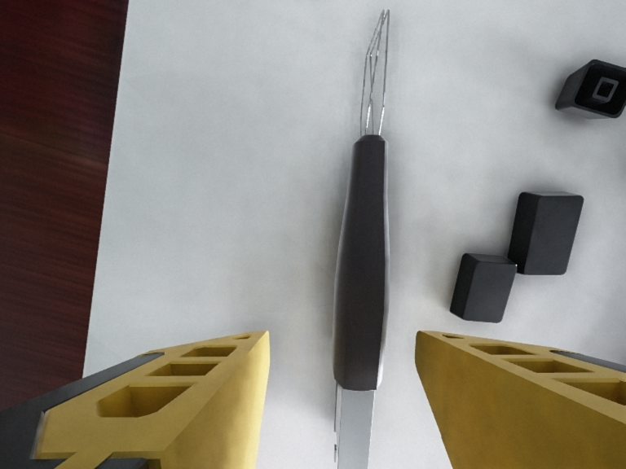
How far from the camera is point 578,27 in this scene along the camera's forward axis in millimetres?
75

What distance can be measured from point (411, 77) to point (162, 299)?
0.434 ft

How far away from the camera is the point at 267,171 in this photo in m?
0.088

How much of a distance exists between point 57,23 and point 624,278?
1.307 metres

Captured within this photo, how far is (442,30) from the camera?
0.076 m

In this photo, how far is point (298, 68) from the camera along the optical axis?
0.080 meters

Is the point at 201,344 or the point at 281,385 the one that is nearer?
the point at 201,344

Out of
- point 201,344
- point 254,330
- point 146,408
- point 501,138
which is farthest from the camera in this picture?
point 254,330

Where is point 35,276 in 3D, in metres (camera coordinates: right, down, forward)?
(-1.105, 0.167, 0.909)

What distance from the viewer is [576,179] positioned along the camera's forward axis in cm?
8.5

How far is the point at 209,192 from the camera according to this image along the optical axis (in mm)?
90

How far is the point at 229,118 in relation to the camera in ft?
0.275

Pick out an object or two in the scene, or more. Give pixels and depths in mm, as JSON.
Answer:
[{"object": "removed black keycap", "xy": [546, 255], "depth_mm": 84}, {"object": "dark handled utensil", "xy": [358, 226], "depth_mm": 69}]

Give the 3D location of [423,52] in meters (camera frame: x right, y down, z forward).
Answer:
(0.038, -0.062, 0.078)

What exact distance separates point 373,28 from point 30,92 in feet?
4.091

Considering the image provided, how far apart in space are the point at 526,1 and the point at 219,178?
0.392ft

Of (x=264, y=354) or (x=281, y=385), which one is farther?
(x=281, y=385)

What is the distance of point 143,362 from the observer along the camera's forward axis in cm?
4.8
